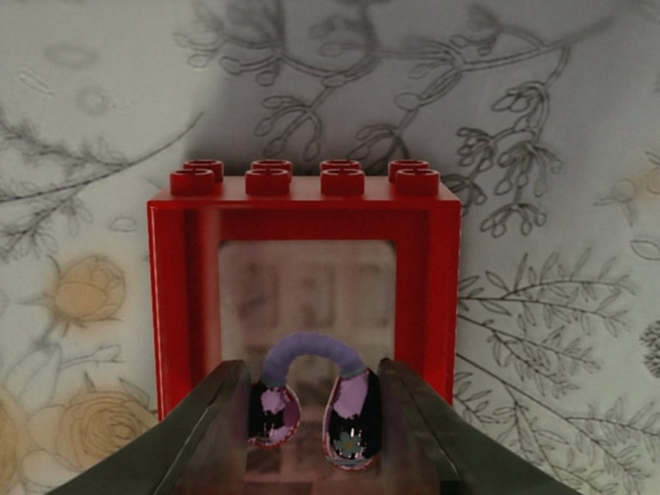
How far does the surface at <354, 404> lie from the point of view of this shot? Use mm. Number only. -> 140
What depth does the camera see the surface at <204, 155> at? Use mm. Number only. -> 186
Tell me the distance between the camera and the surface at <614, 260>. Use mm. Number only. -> 194
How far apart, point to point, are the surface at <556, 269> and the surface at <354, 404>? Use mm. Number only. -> 80
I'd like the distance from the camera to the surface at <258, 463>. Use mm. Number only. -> 202
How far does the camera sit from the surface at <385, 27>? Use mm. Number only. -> 180
